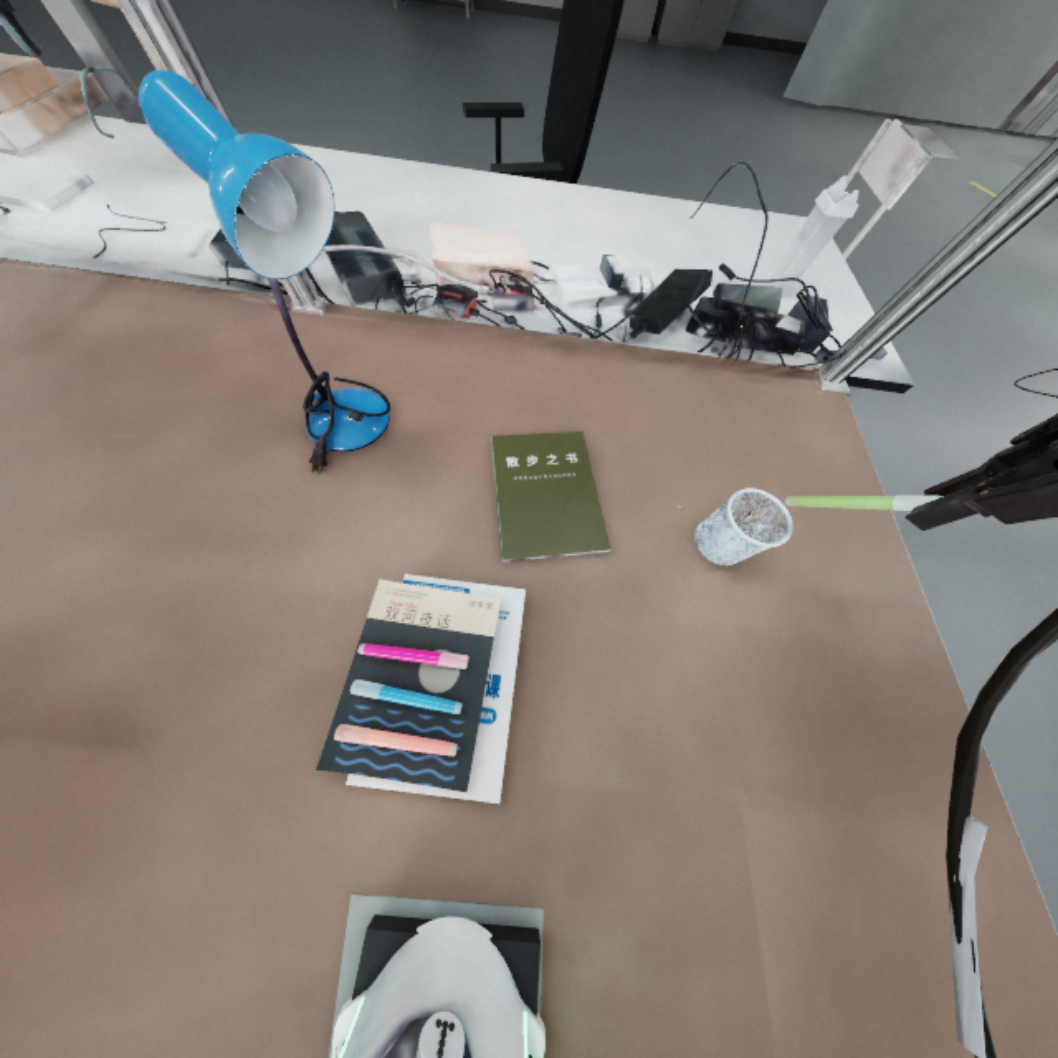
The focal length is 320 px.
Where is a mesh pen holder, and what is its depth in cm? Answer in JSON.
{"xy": [708, 551], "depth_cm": 51.1}
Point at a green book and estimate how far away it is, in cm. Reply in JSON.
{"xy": [546, 501], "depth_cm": 53.8}
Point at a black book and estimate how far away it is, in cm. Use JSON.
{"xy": [440, 630], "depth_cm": 40.9}
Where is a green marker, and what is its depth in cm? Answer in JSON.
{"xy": [878, 501], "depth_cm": 34.3}
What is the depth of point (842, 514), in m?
0.576
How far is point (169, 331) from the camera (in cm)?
65.8
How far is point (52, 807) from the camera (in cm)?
35.4
